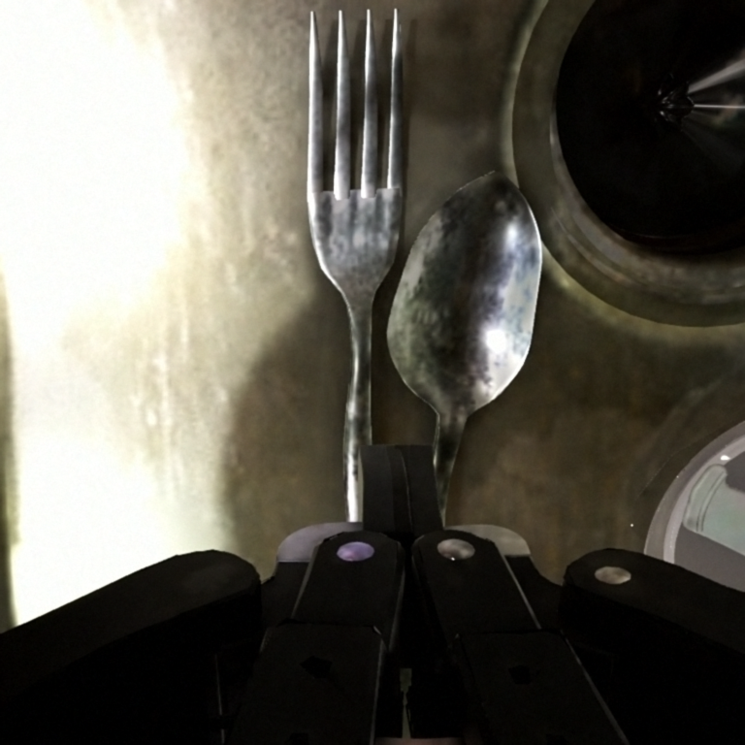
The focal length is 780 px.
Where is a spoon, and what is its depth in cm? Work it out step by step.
Location: (476, 314)
Edge pixels: (388, 321), (521, 365)
Size in pixels = sqrt((521 - 388)**2 + (365 - 321)**2) = 140 px
Real size ~ 3.7 cm
Depth = focal length * real size / size in pixels = 780 * 3.7 / 140 = 20.6 cm
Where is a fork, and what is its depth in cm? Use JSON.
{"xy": [357, 245], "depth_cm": 19.7}
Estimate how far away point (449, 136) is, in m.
0.195
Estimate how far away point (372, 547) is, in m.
0.100
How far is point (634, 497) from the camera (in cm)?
21.9
